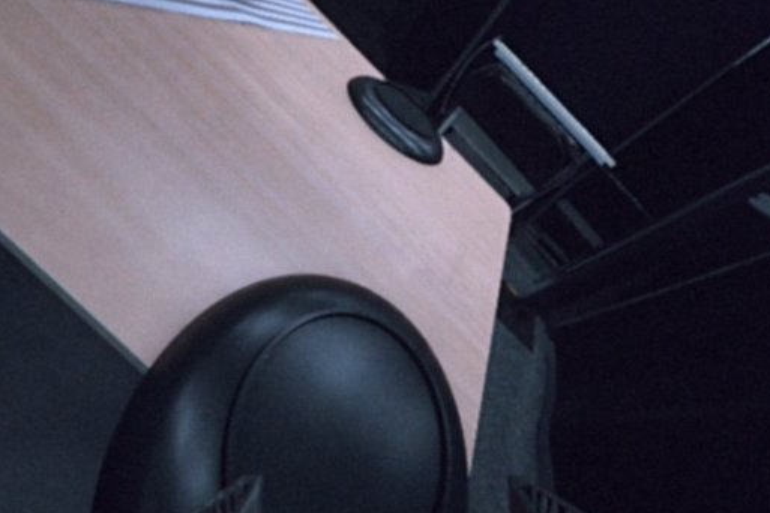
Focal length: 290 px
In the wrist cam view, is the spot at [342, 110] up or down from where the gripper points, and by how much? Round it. up: 30 cm
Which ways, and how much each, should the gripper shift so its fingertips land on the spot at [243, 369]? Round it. left: 8 cm, up: 3 cm, forward: 4 cm
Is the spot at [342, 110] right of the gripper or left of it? left
